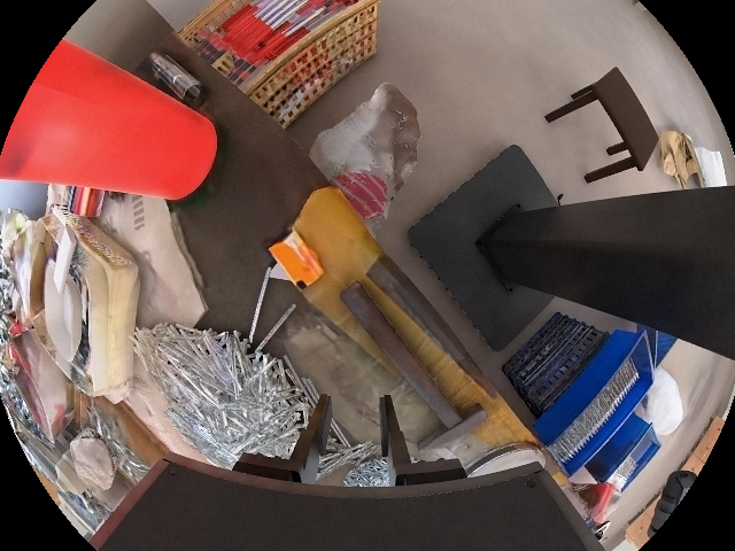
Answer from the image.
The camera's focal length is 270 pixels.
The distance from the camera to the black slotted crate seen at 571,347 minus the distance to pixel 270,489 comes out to 54.7cm.
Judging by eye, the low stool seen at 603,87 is 41.6cm from the camera.
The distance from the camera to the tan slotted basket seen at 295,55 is 44.6cm.
